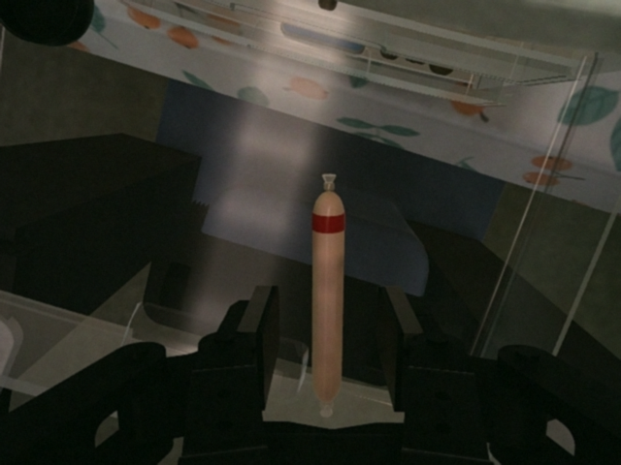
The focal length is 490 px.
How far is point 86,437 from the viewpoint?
89mm

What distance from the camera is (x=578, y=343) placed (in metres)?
0.457

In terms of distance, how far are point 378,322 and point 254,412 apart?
8.2 cm

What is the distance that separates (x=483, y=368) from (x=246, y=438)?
0.062m

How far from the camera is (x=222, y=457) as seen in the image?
0.214ft

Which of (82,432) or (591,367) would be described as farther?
(591,367)

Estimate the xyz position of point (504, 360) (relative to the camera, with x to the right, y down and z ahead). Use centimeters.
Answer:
(4.1, 2.8, 10.5)

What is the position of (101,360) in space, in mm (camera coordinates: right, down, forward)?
(-45, 28, 106)

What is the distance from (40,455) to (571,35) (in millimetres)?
128

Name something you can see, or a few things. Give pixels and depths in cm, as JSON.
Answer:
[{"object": "sausage", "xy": [329, 362], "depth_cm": 17.4}]

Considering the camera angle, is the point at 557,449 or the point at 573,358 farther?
the point at 573,358

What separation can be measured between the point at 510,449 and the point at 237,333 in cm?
6.6

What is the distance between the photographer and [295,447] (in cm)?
8.0

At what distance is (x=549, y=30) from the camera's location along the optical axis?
0.101 metres

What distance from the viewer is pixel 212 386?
0.284ft

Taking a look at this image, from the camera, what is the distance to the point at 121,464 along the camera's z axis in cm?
10.3

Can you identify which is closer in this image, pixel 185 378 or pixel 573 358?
pixel 185 378

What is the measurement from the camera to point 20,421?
8.5 centimetres
